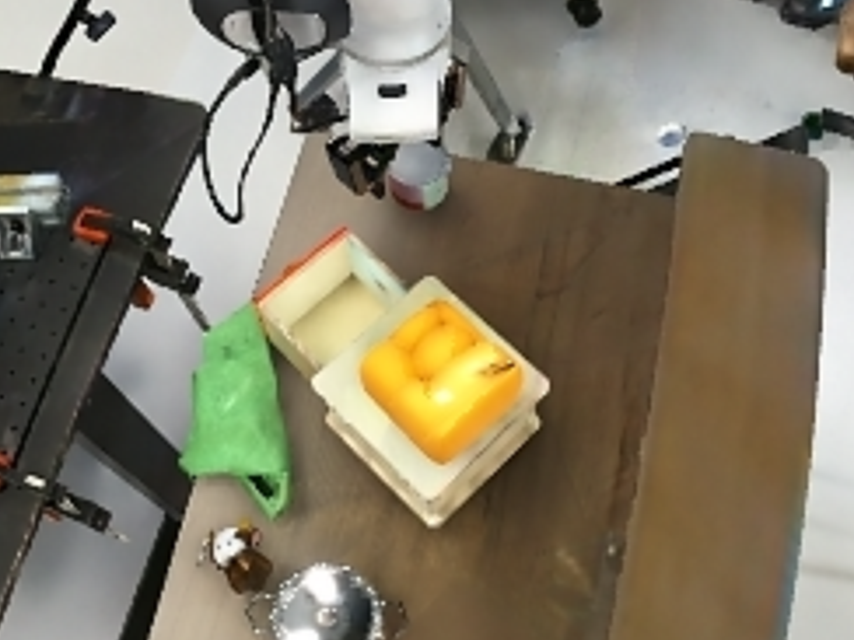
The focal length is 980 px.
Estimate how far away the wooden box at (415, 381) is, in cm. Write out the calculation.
Real size ≈ 27.0 cm
Edges: (296, 262), (500, 466)
Size in the image = √((500 - 296)² + (466 - 262)²) = 288 px
Distance from the camera = focal length · real size / size in the image = 980 · 27.0 / 288 = 91.9 cm
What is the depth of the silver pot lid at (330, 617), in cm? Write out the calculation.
Real size ≈ 10.0 cm
Edges: (273, 617), (384, 617)
Size in the image = 384 - 273 = 111 px
Distance from the camera = focal length · real size / size in the image = 980 · 10.0 / 111 = 88.3 cm
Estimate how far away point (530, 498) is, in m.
0.901
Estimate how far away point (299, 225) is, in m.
1.031
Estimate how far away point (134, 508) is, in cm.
166.3
